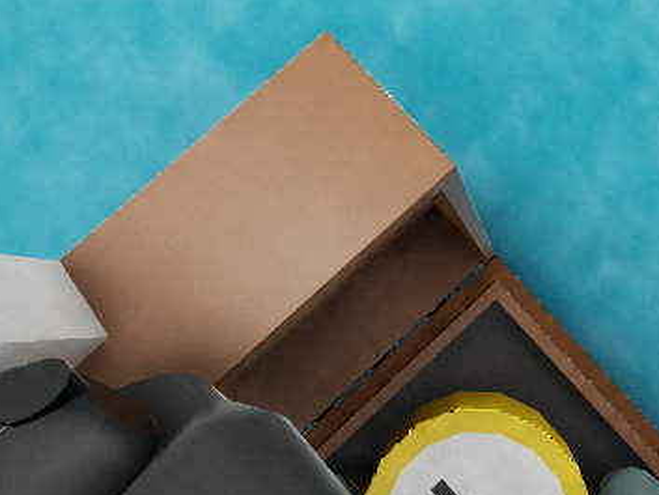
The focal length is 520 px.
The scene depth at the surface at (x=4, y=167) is 6.3 inches.
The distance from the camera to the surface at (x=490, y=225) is 5.0 inches.
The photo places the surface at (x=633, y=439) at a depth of 4.2 inches.
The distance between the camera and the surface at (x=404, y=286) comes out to 4.8 inches.
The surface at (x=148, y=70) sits 5.9 inches from the camera.
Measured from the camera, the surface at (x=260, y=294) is 2.1 inches away.
